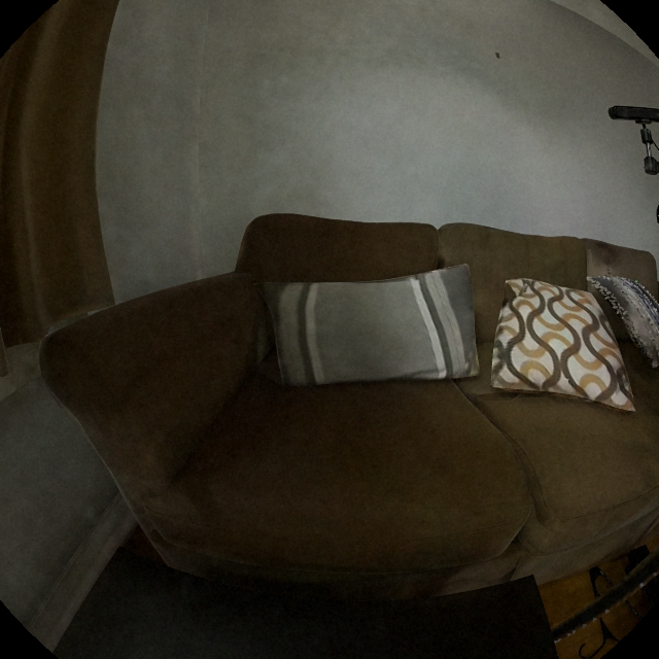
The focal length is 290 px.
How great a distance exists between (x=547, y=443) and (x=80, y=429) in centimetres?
82.0

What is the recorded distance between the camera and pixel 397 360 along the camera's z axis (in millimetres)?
733

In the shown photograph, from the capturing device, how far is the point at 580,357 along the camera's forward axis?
54.0 cm

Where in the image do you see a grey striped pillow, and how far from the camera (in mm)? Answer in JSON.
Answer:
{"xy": [336, 349], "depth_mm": 740}

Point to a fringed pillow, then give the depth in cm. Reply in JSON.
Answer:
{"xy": [645, 323], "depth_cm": 55.7}

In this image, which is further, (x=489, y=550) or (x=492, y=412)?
(x=492, y=412)

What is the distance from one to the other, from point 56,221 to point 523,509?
0.96 meters

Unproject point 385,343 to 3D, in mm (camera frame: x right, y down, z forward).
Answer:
(144, 36, 742)

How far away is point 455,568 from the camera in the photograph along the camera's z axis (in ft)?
1.17

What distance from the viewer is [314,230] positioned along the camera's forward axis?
3.019ft

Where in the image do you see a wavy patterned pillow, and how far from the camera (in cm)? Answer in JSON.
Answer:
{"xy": [559, 362], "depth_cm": 55.1}

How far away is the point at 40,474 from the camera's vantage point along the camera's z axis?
0.40 meters

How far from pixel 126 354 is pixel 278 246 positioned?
646 millimetres

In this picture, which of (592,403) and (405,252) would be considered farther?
(405,252)

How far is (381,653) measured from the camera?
0.537ft

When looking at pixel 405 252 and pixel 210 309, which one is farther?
pixel 405 252

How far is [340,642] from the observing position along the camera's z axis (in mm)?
181

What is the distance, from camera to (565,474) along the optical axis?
33.0 cm

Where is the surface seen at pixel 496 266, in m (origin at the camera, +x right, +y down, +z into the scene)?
(0.575, -0.218, 0.882)

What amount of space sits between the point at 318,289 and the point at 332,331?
125 mm
